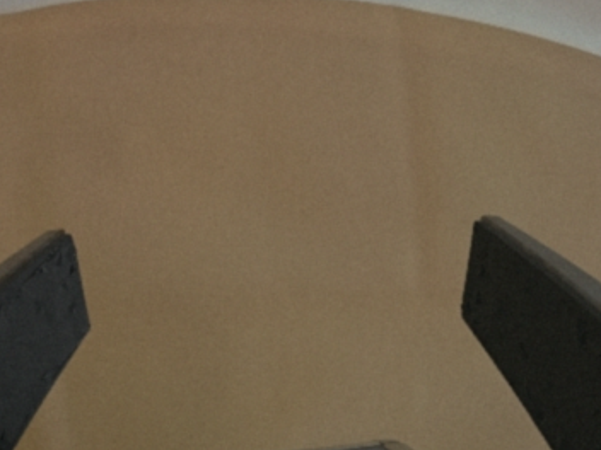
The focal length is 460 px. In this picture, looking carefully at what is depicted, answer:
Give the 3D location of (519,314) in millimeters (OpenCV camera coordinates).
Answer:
(36, 14, 69)

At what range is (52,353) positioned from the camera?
0.236 feet

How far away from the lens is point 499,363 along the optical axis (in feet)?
0.250

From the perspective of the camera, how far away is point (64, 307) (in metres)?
0.080

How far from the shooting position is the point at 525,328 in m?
0.067

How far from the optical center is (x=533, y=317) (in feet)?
0.213

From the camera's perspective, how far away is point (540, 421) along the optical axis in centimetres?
6.0

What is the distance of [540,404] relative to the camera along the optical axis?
0.196 feet

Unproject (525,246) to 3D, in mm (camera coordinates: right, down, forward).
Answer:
(38, 3, 73)

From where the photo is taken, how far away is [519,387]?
0.222 ft

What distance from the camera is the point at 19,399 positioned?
59mm

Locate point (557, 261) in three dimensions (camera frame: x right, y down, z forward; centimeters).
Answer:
(4.1, 0.5, 6.6)
